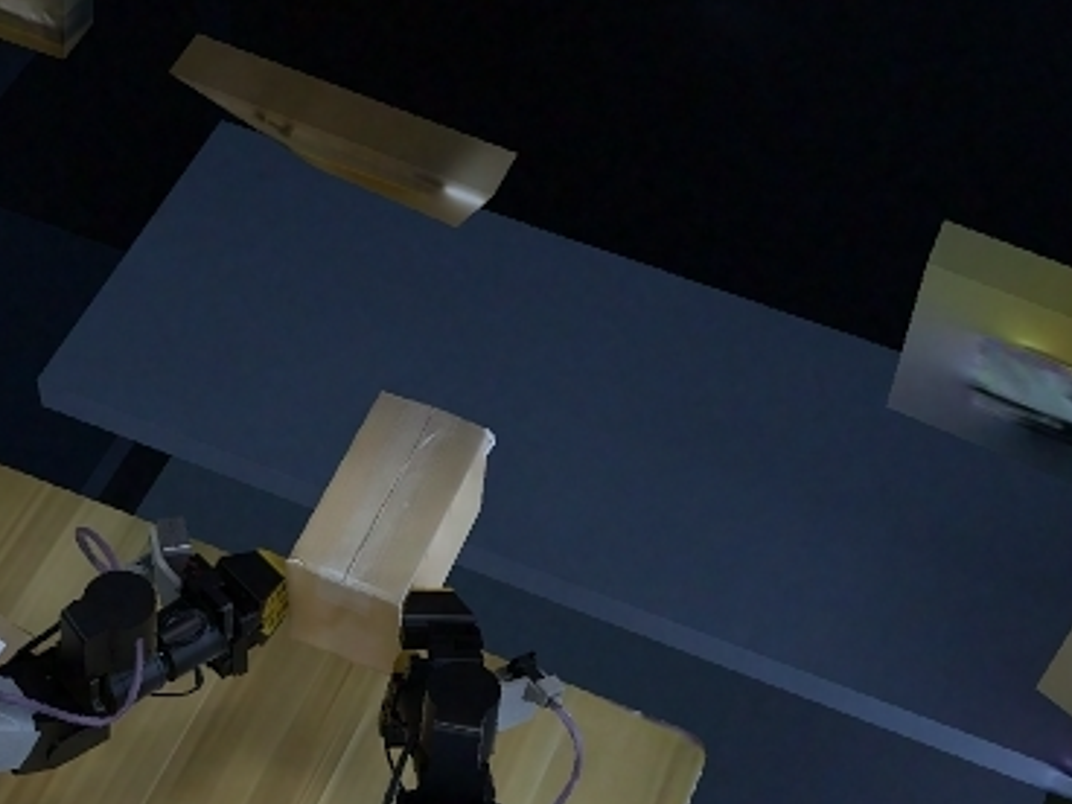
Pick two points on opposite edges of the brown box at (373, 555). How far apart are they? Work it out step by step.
Physical size ≈ 23.1 cm
Edges: (325, 651), (446, 410)
Apparent size = √((446 − 325)² + (651 − 410)²) = 270 px
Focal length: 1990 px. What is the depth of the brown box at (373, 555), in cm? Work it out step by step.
Distance = focal length × physical size / apparent size = 1990 × 23.1 / 270 = 170.3 cm
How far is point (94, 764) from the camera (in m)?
1.803
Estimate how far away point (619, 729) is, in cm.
184.0
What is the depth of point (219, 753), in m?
1.813
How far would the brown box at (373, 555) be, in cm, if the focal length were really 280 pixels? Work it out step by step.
Distance = focal length × physical size / apparent size = 280 × 23.1 / 270 = 24.0 cm
